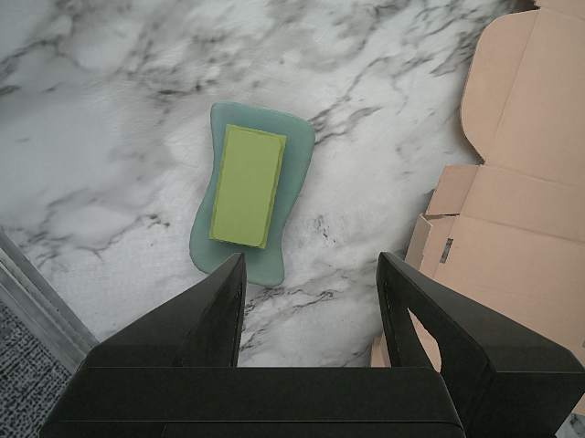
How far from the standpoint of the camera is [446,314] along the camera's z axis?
86mm

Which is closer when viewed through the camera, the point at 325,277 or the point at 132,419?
the point at 132,419

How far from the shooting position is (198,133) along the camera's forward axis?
0.753ft

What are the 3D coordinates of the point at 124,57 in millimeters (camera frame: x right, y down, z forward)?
(-102, -99, 215)

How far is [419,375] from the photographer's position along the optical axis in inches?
2.53

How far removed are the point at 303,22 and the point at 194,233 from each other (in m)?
0.147

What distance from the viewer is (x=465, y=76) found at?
234 millimetres

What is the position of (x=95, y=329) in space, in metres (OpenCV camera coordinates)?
(-0.142, 0.080, 0.256)

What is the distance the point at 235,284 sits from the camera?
0.395 feet

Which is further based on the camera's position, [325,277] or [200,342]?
[325,277]

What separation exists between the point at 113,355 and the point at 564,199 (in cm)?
29.8

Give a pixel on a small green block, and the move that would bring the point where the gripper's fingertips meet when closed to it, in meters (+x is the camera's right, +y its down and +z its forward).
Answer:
[247,203], offset (-0.032, -0.028, 0.042)

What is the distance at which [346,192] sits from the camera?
0.809 ft

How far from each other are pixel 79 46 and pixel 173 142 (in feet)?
0.250

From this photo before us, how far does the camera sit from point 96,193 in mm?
233

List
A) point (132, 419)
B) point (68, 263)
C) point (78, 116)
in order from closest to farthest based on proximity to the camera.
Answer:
point (132, 419), point (78, 116), point (68, 263)

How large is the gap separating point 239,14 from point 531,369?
227 mm

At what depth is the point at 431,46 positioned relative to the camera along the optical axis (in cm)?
22.8
